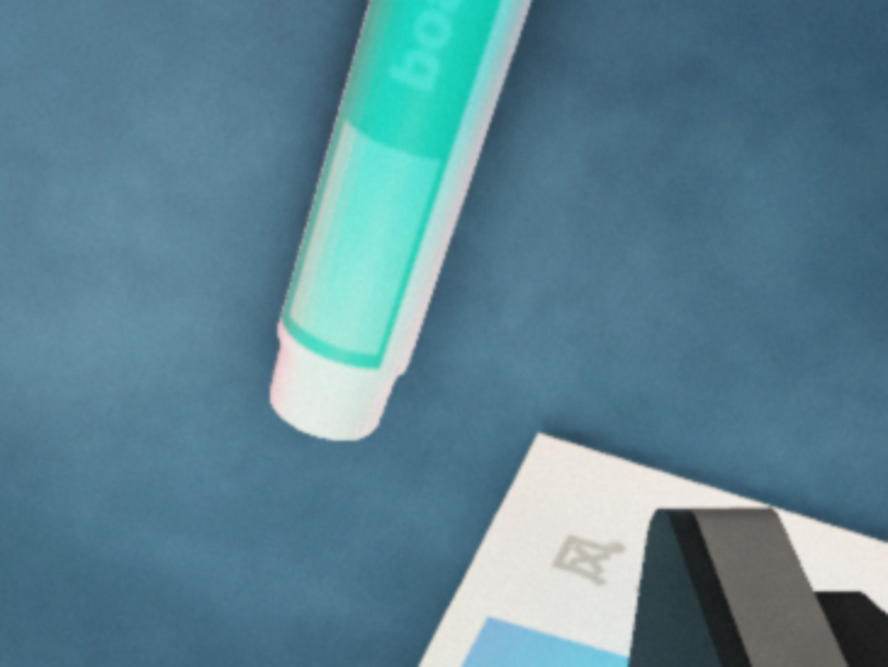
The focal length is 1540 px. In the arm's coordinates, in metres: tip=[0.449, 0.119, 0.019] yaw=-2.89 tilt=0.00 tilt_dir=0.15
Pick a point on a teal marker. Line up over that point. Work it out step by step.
Teal marker: pixel (400, 213)
Spot straight below the gripper: (293, 120)
Offset right in the image: about 0.011 m
Offset up in the image: about -0.004 m
Image right, in the arm's axes = (cos(yaw), sin(yaw)) = (cos(-2.89), sin(-2.89)) = (-0.969, -0.249)
Image up, in the arm's axes = (-sin(yaw), cos(yaw)) = (0.249, -0.969)
Move = offset right * image right + offset up * image up = 0.011 * (-0.969, -0.249) + (-0.004) * (0.249, -0.969) = (-0.012, 0.001) m
New position = tip + move = (0.449, 0.119) + (-0.012, 0.001) = (0.437, 0.120) m
Length of the move = sqrt((-0.012)^2 + 0.001^2) = 0.012 m
Lined up before the move (within 0.02 m)? 0.012 < 0.02, so yes
